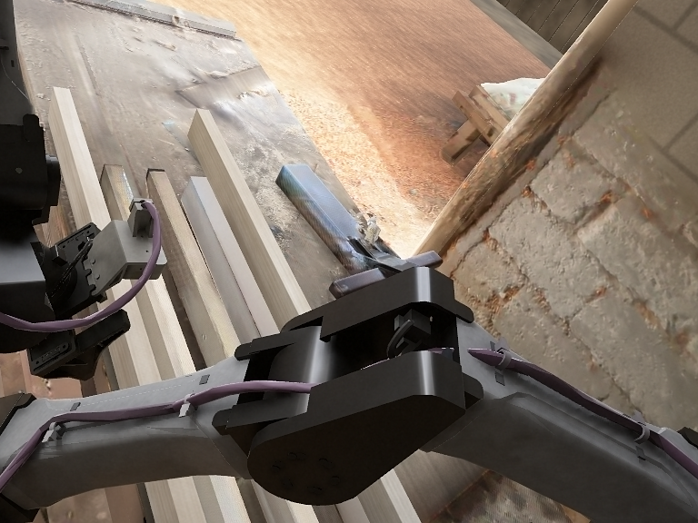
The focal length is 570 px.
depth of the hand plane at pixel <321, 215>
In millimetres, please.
~989 millimeters
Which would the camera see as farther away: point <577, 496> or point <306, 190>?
Point <306, 190>
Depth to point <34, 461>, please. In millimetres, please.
~358 millimeters
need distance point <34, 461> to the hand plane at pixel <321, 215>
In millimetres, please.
~682 millimeters
